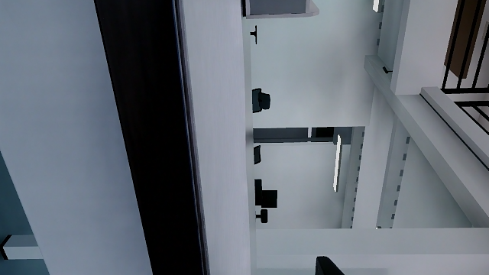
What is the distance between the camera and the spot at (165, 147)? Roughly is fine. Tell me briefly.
Its depth is about 4 inches.
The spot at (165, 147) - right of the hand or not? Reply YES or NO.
NO.
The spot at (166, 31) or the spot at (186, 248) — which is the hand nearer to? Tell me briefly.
Should be the spot at (186, 248).
